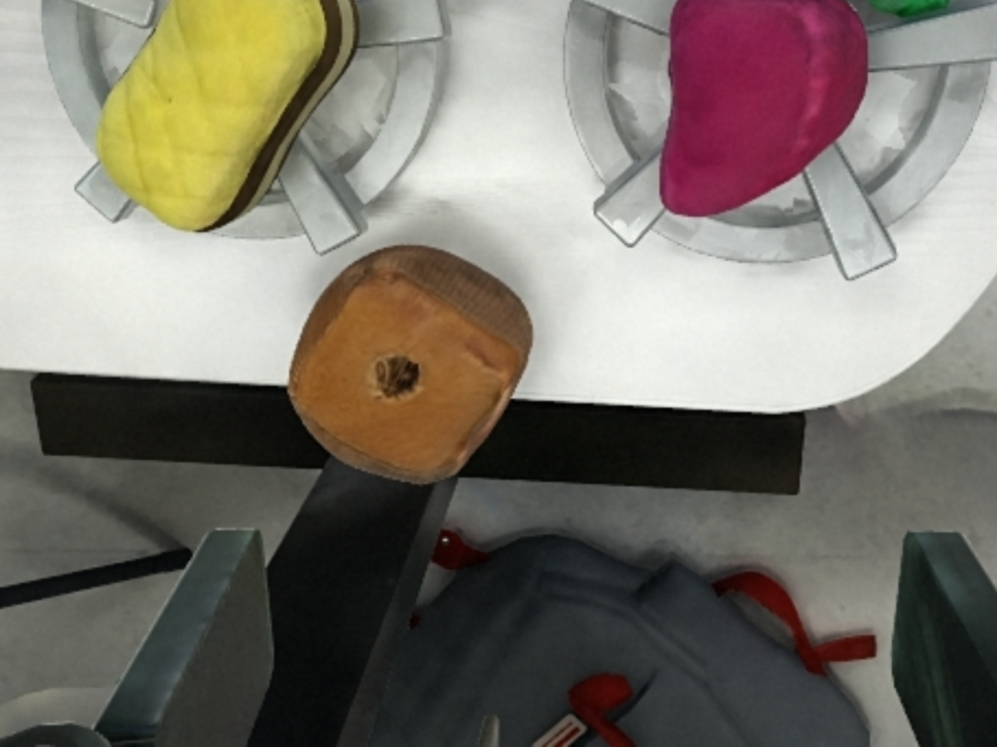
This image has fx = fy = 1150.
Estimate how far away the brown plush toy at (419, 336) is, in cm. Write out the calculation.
Physical span ≈ 7.5 cm
Endpoints: (355, 466), (460, 256)
Apparent span = √((460 − 355)² + (466 − 256)²) = 235 px
Distance = focal length × physical span / apparent span = 1150 × 7.5 / 235 = 36.7 cm
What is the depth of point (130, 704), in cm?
10.5
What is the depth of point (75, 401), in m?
0.902
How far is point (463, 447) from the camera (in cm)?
36.7
